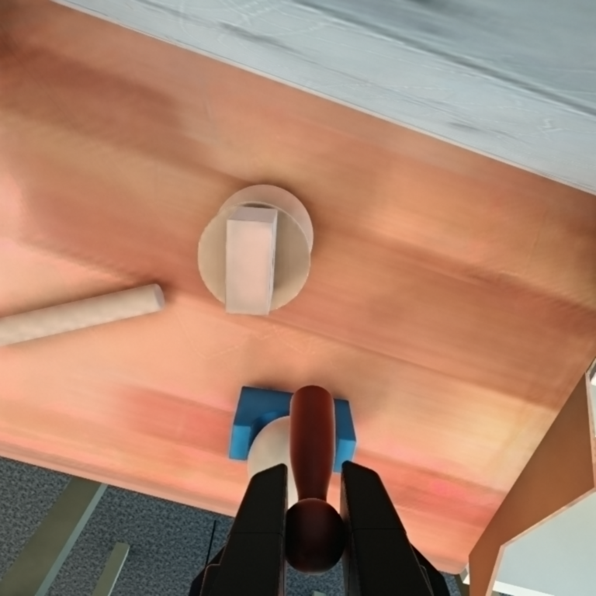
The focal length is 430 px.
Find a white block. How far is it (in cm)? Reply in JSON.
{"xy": [244, 291], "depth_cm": 13.0}
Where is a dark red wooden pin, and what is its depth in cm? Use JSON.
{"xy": [320, 549], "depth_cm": 10.2}
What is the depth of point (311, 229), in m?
0.192
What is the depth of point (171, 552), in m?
0.974
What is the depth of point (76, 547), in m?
0.971
